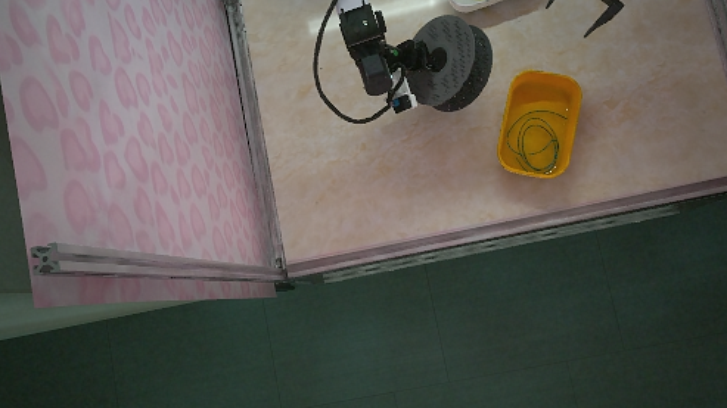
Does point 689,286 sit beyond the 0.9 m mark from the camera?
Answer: yep
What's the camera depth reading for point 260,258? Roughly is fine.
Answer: 1.6 m
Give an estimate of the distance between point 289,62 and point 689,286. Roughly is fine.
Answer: 1.5 m
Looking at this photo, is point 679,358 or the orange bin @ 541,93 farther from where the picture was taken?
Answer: point 679,358
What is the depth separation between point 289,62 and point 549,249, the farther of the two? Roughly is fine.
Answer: 0.6 m
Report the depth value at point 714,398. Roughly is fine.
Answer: 2.1 m
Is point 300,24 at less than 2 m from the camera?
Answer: yep
